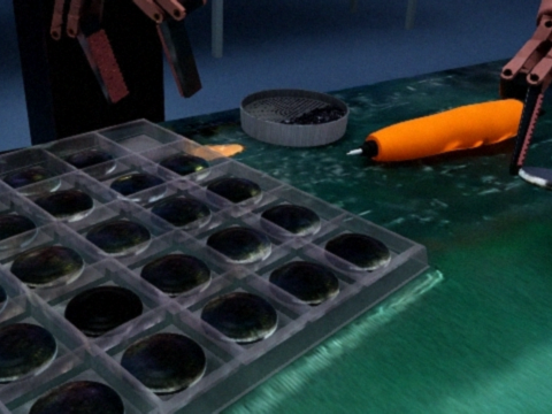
(1) What distance separates the spot at (x=90, y=120) from the camera? Measure in millimeters.
Solution: approx. 795 millimeters
(2) I want to know how far the round perforated dish at (x=296, y=107) is from the camera. Measure in millimeters.
Solution: approx. 702 millimeters
(3) Could you work out the distance between the round perforated dish at (x=296, y=107) and the orange screwdriver at (x=415, y=138)? Measure in millimeters.
Solution: approx. 144 millimeters
(4) Along the optical axis, what's the offset from the spot at (x=36, y=405) to the orange screwdriver at (x=415, y=138)? Measure in millimeters.
Solution: approx. 290 millimeters
(5) What is the distance between the spot at (x=32, y=360) and the spot at (x=36, y=405), measured point to point? Measure in millimeters.
Solution: approx. 33 millimeters
(6) the camera and the spot at (x=541, y=84) more than 200 millimeters apart?
Solution: yes
